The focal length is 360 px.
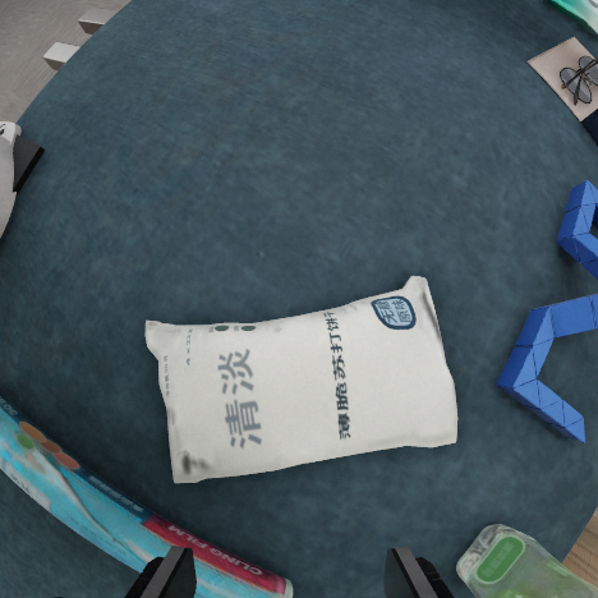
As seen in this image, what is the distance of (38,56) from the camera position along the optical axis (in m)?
1.09

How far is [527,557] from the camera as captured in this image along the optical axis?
6.58 inches

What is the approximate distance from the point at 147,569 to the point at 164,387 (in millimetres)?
132

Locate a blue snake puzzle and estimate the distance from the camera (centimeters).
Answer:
(539, 320), 22.5 centimeters

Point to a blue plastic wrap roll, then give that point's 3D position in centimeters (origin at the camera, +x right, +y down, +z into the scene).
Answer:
(125, 520), at (-11.6, 14.7, 18.8)

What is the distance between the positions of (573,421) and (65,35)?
6.769 ft

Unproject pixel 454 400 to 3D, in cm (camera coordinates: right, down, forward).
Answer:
(10.3, 6.6, 21.5)

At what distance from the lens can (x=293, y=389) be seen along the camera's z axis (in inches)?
7.94

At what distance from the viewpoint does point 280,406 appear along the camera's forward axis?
204 mm

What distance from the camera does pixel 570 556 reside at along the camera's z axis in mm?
577

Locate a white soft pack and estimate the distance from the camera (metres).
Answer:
[312,383], 0.202 metres

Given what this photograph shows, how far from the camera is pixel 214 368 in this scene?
0.20 meters

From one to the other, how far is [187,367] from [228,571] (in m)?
0.14

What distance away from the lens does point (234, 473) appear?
211 millimetres

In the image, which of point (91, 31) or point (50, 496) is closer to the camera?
point (50, 496)

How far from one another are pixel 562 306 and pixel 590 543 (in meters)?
0.83

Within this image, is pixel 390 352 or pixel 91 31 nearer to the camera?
pixel 390 352

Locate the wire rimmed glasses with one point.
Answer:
[579,91]

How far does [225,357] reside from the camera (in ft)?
0.66

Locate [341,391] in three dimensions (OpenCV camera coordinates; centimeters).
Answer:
(2.5, 5.4, 20.5)

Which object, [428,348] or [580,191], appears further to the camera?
[580,191]
